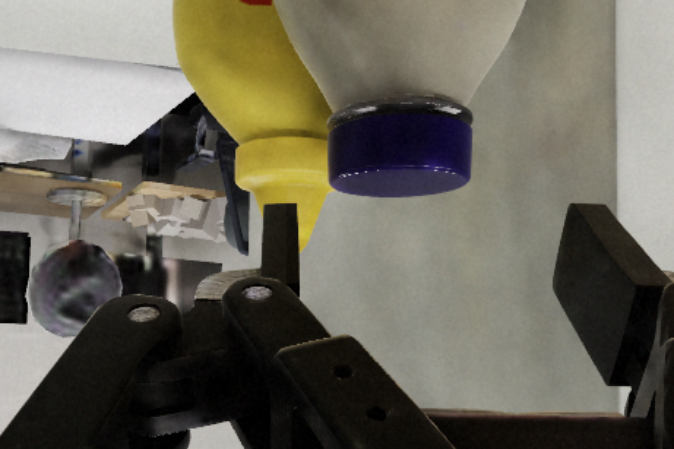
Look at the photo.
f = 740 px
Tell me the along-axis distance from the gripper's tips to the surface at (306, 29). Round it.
6 centimeters
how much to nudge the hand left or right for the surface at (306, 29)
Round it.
left: 3 centimeters
